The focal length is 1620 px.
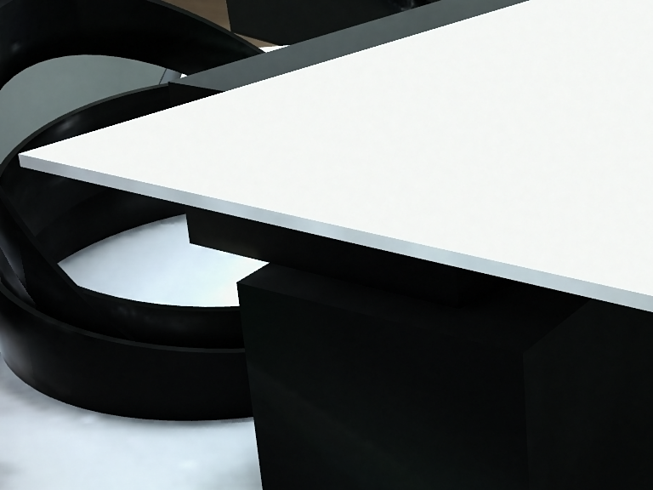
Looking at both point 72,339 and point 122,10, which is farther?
point 122,10

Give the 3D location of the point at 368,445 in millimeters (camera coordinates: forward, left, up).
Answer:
(482, -12, -59)

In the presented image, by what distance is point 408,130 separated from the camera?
1.418 ft

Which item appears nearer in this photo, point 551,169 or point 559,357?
point 551,169

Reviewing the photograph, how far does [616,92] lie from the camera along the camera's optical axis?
0.445m

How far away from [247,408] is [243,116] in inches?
6.34

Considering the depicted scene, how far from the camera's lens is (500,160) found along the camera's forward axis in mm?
407

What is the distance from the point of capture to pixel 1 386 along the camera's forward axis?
62.6 cm

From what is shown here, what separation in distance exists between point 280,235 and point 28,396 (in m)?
0.169

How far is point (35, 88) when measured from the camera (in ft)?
4.220

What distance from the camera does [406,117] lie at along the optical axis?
441mm

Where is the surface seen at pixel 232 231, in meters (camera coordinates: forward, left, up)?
(0.505, 0.029, 0.004)

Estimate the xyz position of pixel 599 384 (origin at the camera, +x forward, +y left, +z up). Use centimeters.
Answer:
(47.2, -8.0, -4.0)

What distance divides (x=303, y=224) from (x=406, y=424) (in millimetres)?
105

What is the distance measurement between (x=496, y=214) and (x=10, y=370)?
31.3 centimetres

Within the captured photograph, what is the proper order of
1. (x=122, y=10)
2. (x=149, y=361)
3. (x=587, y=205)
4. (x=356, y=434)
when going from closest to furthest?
(x=587, y=205)
(x=356, y=434)
(x=149, y=361)
(x=122, y=10)

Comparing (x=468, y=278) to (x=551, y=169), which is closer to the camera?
(x=551, y=169)

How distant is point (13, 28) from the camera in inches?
26.64

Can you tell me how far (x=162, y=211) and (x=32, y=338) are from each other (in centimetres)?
16.7

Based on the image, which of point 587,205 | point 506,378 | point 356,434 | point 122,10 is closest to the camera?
point 587,205

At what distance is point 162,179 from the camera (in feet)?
1.364

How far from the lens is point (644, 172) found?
39.2 cm

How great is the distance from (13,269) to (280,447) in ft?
0.510
